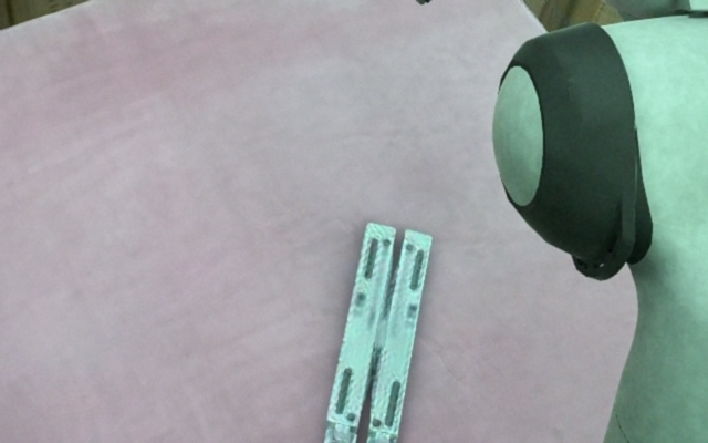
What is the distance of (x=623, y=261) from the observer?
0.627 meters

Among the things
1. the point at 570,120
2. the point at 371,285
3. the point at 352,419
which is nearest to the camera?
the point at 570,120

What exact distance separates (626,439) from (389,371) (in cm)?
60.0

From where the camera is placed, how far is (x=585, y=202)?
61.8 centimetres

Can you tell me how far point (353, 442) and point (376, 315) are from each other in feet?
0.427

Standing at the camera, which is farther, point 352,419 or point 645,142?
point 352,419

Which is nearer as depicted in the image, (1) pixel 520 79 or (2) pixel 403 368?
(1) pixel 520 79

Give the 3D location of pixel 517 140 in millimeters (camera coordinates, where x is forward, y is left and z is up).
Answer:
(635, -76, 38)

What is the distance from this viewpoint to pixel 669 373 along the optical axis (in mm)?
628

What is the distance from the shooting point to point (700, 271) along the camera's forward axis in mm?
619

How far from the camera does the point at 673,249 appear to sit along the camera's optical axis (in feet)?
2.056

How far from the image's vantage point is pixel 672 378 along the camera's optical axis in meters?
0.627

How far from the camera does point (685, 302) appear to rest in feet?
2.029

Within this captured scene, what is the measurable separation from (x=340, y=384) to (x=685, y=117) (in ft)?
2.226

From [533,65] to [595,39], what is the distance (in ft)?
0.101

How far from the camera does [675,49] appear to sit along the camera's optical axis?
0.627 m

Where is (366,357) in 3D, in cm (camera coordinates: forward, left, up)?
(126.3, -1.2, -12.5)
